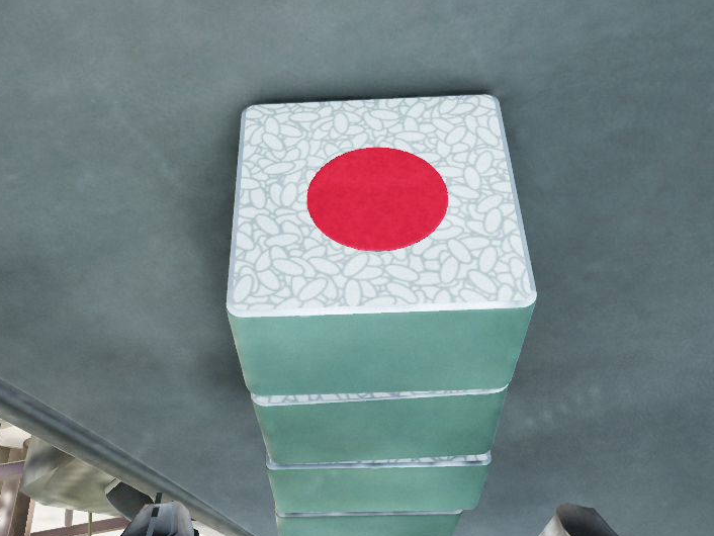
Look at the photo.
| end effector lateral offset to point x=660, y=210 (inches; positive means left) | -2 |
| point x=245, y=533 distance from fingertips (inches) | 6 |
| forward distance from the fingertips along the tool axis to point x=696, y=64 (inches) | 1 |
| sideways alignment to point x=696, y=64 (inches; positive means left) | -2 |
